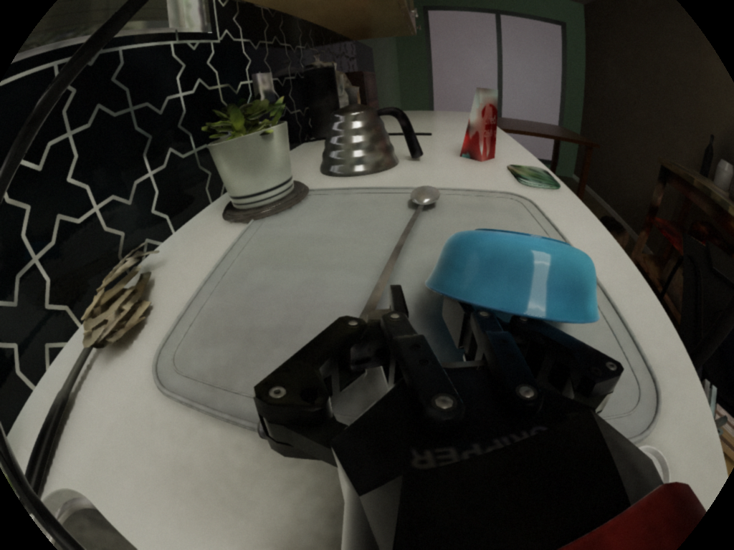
TCP centering move for the steel kettle at (353,123): Left 6 cm; up 17 cm
TCP lateral offset to the plant saucer at (234,215): Left 23 cm
lateral gap from the jaws to the spoon at (426,197): Right 4 cm
EE-frame delta to the utensil at (119,298): Left 28 cm; down 2 cm; forward 3 cm
the potted plant at (246,152) in-plane fingertip correction: Left 19 cm; up 11 cm
the steel kettle at (353,123) forward offset from the fingertips along the approach axis: 36 cm
the spoon at (426,197) ahead of fingertips along the approach axis: 19 cm
